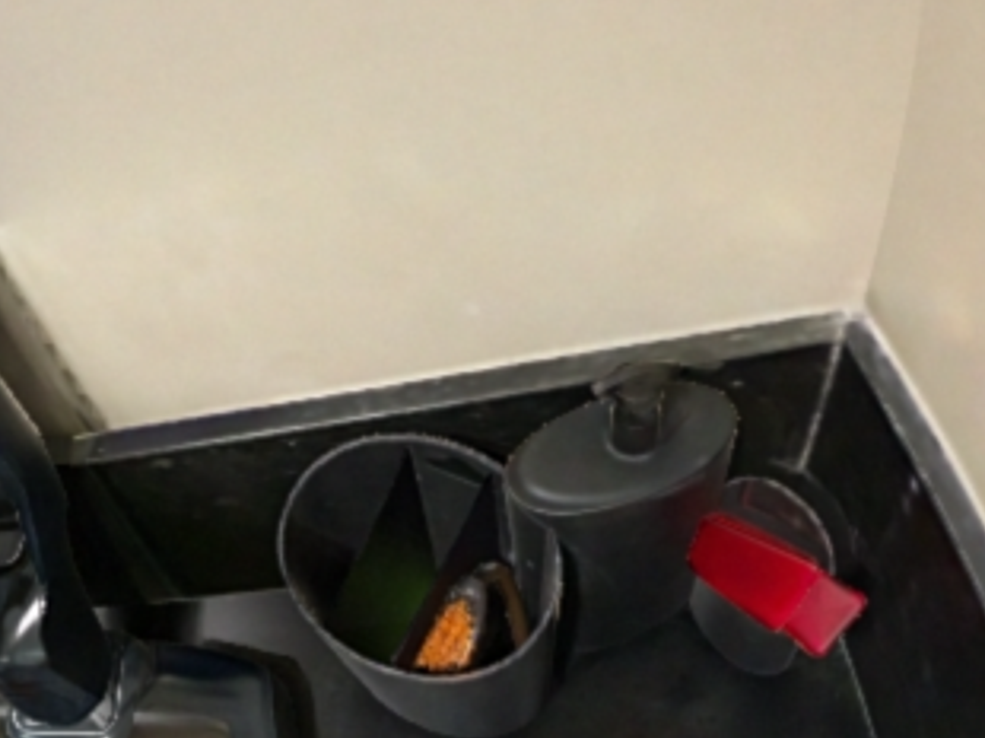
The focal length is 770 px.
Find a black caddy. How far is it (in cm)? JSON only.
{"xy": [366, 593], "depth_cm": 36.8}
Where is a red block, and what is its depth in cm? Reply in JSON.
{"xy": [795, 590], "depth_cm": 31.5}
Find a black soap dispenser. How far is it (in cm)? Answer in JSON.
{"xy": [652, 488], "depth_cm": 31.5}
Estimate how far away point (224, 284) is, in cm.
33.0
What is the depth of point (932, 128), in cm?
26.1
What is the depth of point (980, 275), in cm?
25.0
